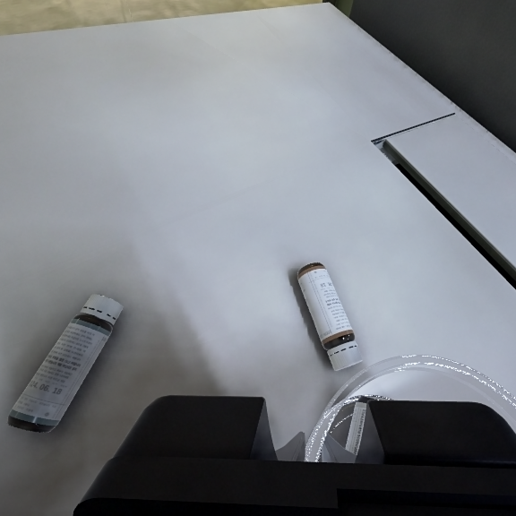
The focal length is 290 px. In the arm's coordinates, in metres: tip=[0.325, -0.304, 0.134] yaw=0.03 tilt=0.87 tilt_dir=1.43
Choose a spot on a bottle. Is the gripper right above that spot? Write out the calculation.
Bottle: pixel (59, 383)
Where the gripper would land: (295, 436)
Gap right in the image ≈ -0.138 m
Gap up in the image ≈ 0.023 m
Image right, in the arm's axes = (cos(yaw), sin(yaw)) = (cos(0.03), sin(0.03)) = (1.000, 0.030)
Image up, in the arm's axes = (-sin(yaw), cos(yaw)) = (-0.030, 1.000)
Move = gap right × image right + gap up × image up = -0.138 × (1.000, 0.030) + 0.023 × (-0.030, 1.000) = (-0.139, 0.019) m
Goal = tip + move = (0.325, -0.304) + (-0.139, 0.019) = (0.186, -0.285) m
Length of the move = √((-0.139)² + 0.019²) = 0.140 m
Lined up (within 0.02 m)? 0.140 ≥ 0.02, so no
